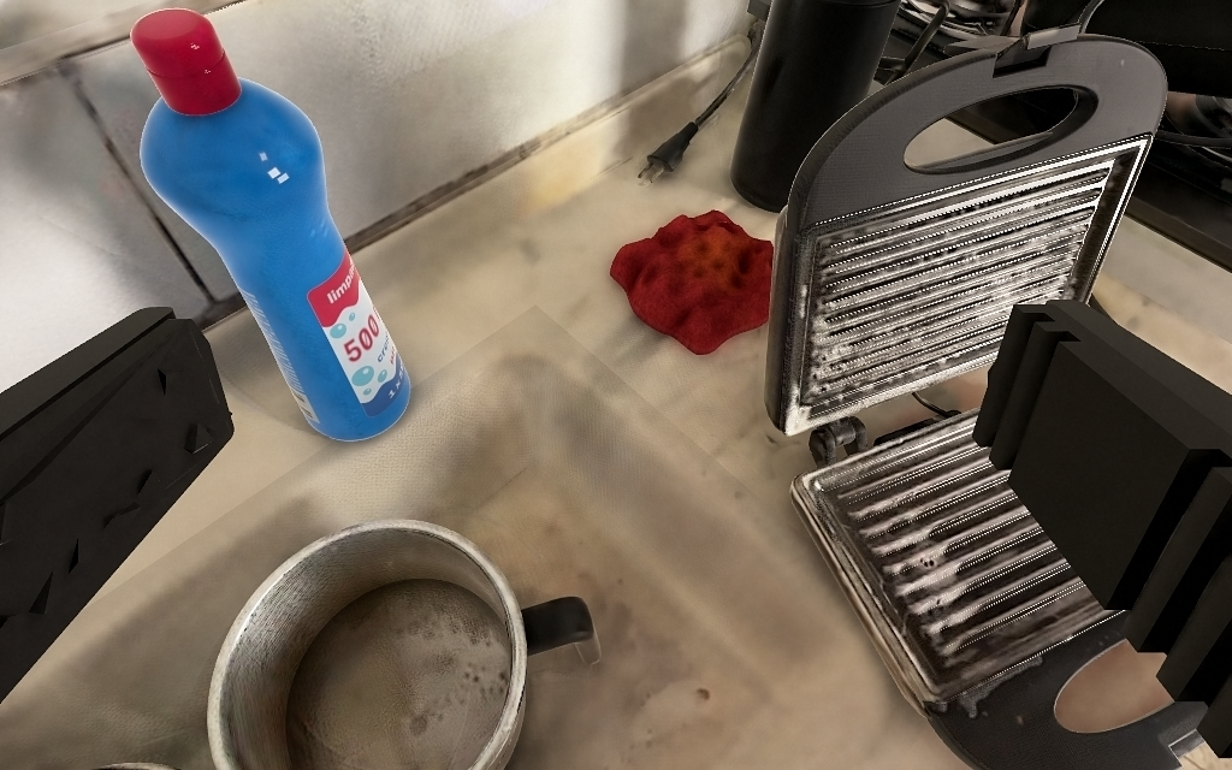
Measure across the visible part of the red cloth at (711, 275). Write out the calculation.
True span ≈ 12.2 cm
Opposite edges: (636, 316), (771, 243)
Apparent span = √((771 − 636)² + (316 − 243)²) = 153 px
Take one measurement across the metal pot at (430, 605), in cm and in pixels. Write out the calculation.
True span ≈ 19.4 cm
Opposite edges: (222, 644), (600, 644)
Apparent span = 600 − 222 = 378 px
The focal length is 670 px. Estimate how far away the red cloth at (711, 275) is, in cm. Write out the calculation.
Depth = focal length × true span / apparent span = 670 × 12.2 / 153 = 53.4 cm
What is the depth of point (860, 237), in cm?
32.8
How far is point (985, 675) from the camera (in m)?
0.33
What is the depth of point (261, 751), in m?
0.34
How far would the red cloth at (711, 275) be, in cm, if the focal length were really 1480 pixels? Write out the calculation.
Depth = focal length × true span / apparent span = 1480 × 12.2 / 153 = 118.0 cm
